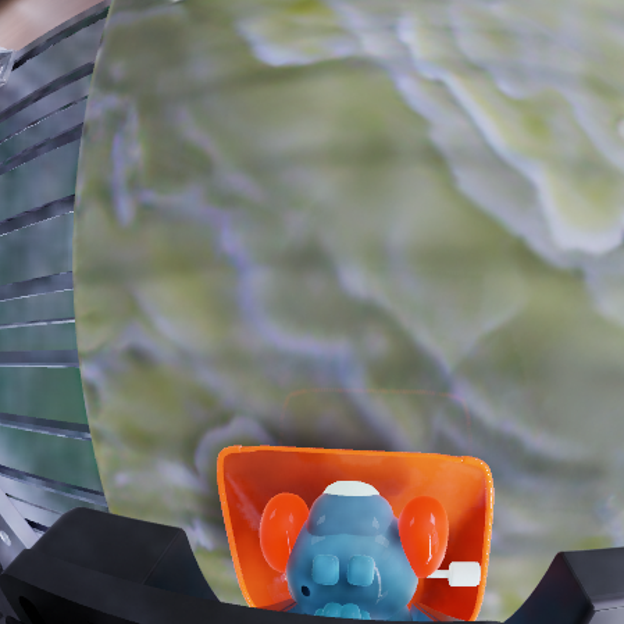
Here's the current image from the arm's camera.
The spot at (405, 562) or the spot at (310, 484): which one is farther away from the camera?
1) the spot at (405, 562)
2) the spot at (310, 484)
2)
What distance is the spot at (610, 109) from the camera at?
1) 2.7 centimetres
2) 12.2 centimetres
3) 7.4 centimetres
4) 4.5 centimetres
2)
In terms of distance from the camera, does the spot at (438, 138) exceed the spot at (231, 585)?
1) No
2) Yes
1)
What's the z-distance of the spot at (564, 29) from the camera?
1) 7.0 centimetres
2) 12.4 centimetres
2)
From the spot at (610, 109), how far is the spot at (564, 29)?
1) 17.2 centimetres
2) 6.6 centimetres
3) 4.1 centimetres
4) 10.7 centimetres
3)
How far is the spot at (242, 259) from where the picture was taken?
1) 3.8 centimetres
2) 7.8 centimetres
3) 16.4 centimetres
3)
